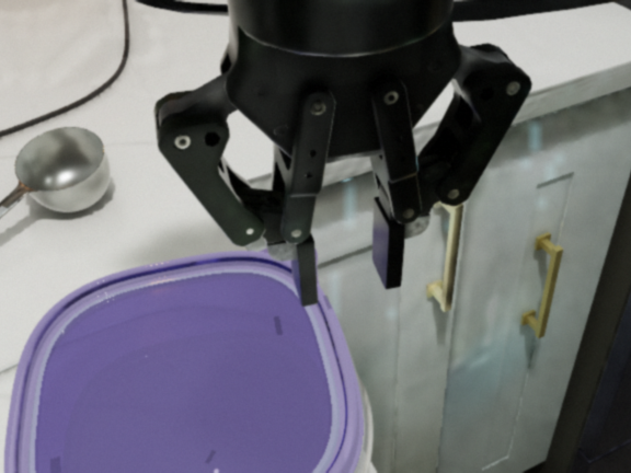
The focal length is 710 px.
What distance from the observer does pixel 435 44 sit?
23.9cm

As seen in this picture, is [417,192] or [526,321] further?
[526,321]

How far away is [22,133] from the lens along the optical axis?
62.8 centimetres

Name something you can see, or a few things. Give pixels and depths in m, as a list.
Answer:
- metal scoop [44, 173]: 0.551 m

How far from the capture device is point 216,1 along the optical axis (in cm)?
83.2

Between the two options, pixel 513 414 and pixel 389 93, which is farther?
pixel 513 414

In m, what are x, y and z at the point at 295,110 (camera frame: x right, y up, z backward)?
(-0.007, 0.043, -0.242)

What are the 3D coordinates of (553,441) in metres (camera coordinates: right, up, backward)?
(0.408, -0.351, -1.207)

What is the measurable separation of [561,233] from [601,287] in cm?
17.4

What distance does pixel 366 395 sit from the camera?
39.2 centimetres

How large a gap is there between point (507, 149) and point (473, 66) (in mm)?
472

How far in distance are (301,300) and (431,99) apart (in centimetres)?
10.3

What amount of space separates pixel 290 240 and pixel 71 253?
0.910 ft

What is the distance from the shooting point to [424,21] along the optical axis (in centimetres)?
20.8

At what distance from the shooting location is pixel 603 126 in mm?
753

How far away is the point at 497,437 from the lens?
1096 millimetres

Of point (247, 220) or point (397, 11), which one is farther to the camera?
point (247, 220)

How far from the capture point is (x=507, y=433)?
1.102 m
